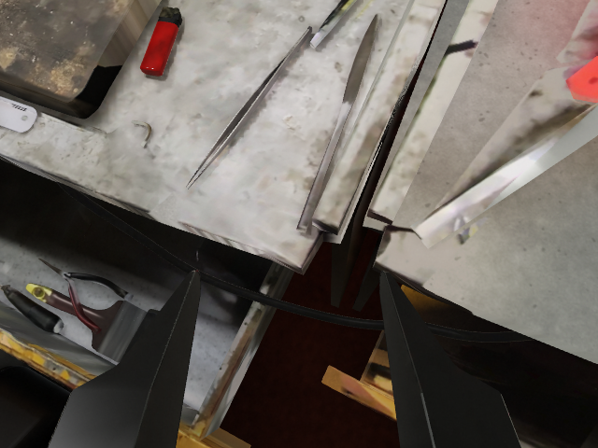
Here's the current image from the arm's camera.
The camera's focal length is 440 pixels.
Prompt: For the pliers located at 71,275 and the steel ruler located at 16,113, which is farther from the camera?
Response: The pliers.

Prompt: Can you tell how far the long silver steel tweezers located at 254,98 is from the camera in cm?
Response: 38.2 centimeters.

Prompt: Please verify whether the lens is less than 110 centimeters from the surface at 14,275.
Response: Yes.

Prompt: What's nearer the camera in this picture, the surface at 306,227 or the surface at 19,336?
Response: The surface at 306,227.

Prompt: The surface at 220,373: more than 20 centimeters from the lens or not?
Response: Yes.

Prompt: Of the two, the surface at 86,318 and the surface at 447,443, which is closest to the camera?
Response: The surface at 447,443.

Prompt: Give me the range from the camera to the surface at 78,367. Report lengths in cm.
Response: 48.5 centimeters.

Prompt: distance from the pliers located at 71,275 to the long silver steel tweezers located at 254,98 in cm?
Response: 36.0 centimeters.

